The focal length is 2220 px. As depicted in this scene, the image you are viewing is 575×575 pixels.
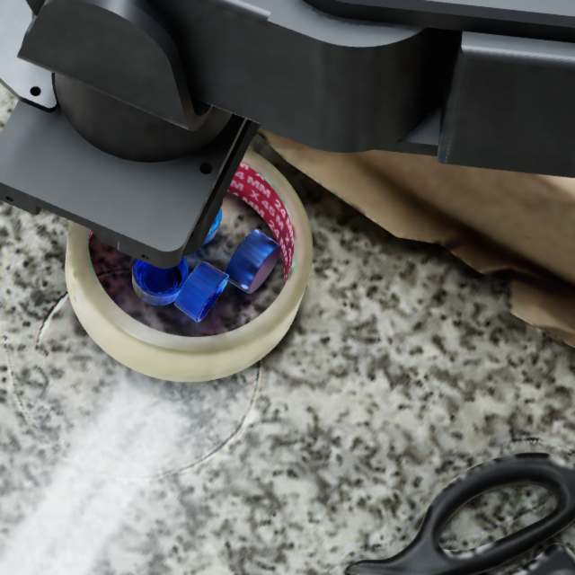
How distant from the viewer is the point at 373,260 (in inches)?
32.65

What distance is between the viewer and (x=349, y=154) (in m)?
0.812

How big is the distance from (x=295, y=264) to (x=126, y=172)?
0.442 feet

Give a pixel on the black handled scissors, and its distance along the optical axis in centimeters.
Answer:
(413, 556), 77.5 centimeters

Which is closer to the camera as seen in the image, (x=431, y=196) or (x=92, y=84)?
(x=92, y=84)

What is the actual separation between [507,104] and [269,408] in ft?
0.800

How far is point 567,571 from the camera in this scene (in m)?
0.780

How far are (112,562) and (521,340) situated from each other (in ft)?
0.572

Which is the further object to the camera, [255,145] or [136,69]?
[255,145]

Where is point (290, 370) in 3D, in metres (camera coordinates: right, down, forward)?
(0.001, 0.030, 0.808)

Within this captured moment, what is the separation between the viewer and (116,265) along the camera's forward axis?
0.815m

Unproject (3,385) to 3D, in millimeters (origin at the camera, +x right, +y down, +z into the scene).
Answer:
(-101, 35, 791)

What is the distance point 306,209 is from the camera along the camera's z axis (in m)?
0.834

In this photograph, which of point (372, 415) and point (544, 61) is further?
point (372, 415)

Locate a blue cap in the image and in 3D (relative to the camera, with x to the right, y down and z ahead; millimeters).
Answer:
(197,305), at (-32, 7, 795)

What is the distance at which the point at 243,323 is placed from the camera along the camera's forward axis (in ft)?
2.666

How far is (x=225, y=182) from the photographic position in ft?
2.302

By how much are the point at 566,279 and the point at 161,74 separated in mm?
264

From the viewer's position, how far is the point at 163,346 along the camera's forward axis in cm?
77.5
